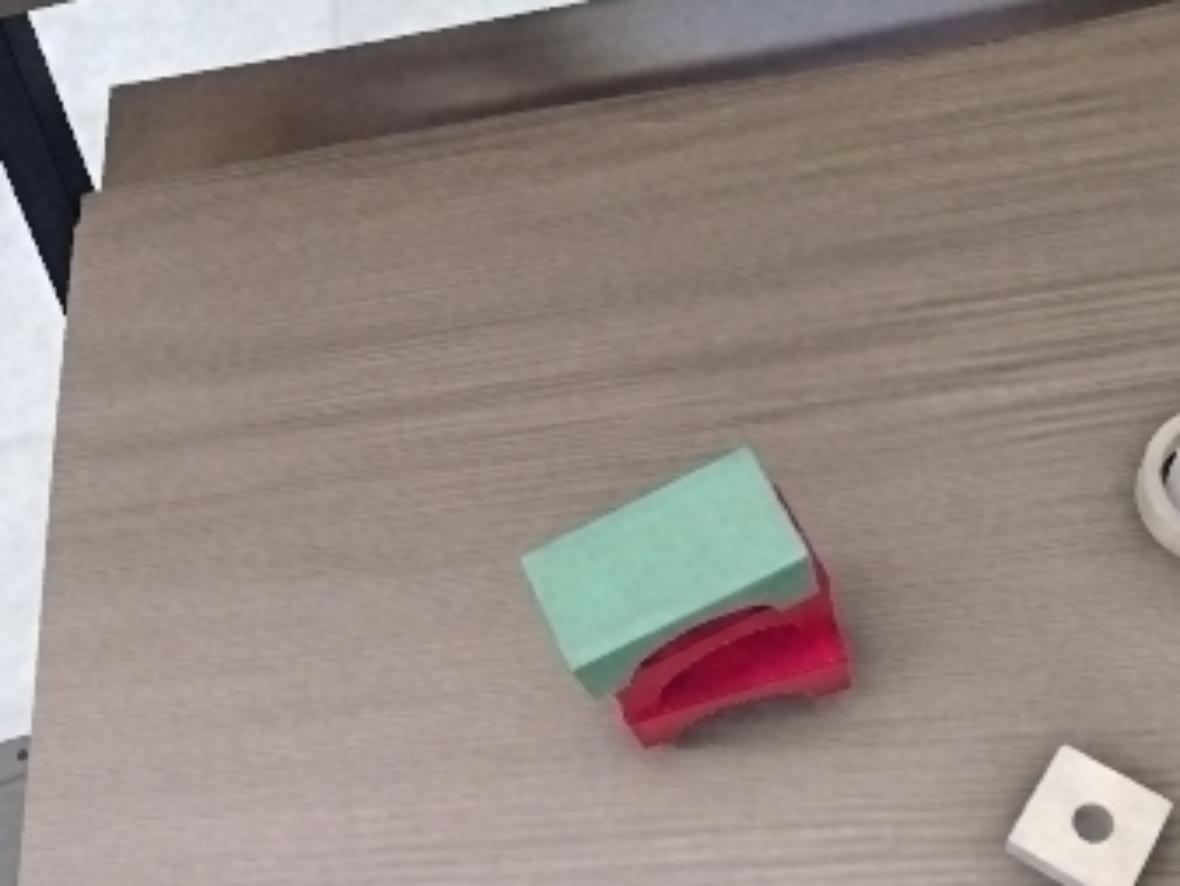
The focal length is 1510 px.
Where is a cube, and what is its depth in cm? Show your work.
Location: (1115, 824)
Endpoints: (1060, 881), (1118, 773)
Size in the image = √((1118 − 1060)² + (881 − 773)²) = 123 px
Physical size ≈ 3.1 cm
Depth = focal length × physical size / size in the image = 1510 × 3.1 / 123 = 38.1 cm
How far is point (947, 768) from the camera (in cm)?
40.3
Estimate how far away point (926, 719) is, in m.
0.410
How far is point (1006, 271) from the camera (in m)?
0.456
